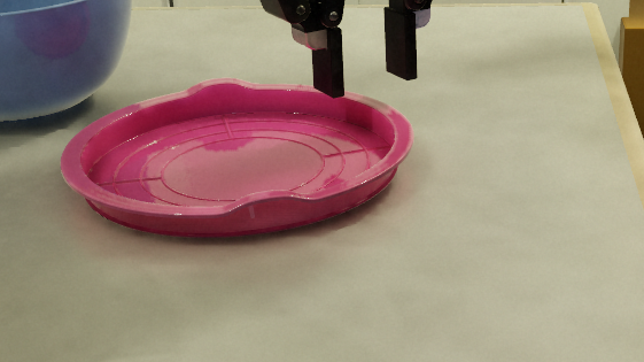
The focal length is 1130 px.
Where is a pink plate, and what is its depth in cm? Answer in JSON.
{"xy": [310, 162], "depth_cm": 58.6}
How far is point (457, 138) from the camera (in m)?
0.619
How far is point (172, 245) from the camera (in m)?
0.508
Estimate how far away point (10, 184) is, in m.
0.575
